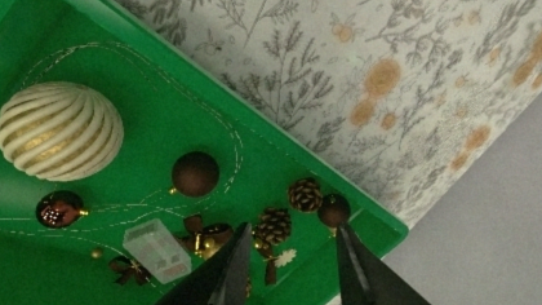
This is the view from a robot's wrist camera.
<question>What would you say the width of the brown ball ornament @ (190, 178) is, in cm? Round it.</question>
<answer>Looks like 4cm.</answer>
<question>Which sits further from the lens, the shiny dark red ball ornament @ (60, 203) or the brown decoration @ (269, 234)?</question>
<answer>The brown decoration is the farther one.</answer>
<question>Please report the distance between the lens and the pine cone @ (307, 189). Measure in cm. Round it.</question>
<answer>It's about 30cm away.</answer>
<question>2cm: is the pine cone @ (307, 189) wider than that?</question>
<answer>Yes.</answer>
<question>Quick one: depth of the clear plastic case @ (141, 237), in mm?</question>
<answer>Around 268mm.</answer>
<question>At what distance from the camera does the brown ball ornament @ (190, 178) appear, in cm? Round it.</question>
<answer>About 23cm.</answer>
